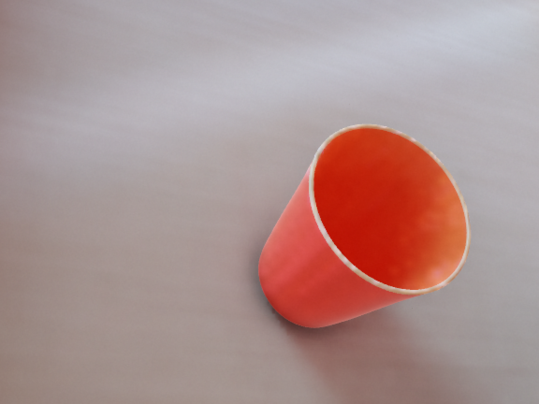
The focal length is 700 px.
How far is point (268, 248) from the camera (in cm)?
31.7
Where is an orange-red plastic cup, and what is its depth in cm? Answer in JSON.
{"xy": [397, 205], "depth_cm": 32.8}
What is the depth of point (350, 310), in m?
0.29
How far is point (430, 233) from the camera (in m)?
0.31
